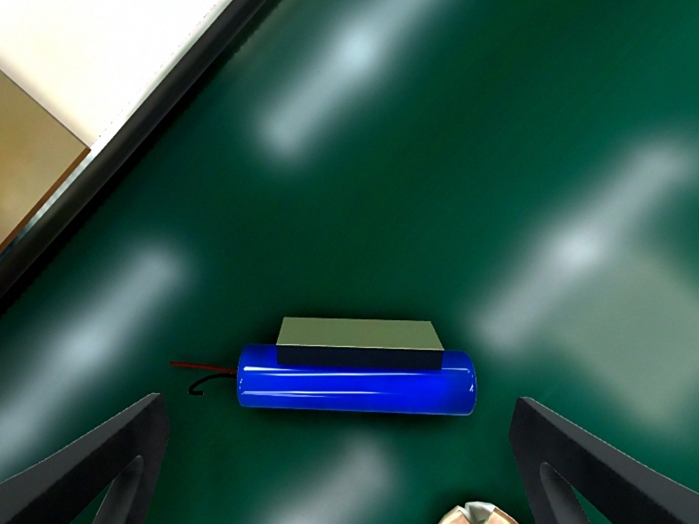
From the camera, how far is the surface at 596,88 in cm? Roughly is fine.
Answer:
Its depth is about 13 centimetres.
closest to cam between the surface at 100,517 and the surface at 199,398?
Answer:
That's the surface at 100,517.
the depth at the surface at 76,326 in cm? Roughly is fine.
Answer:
12 centimetres or so.
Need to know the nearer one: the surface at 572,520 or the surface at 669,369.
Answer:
The surface at 572,520 is nearer.
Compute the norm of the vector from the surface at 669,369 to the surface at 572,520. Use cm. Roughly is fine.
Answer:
Approximately 7 centimetres.
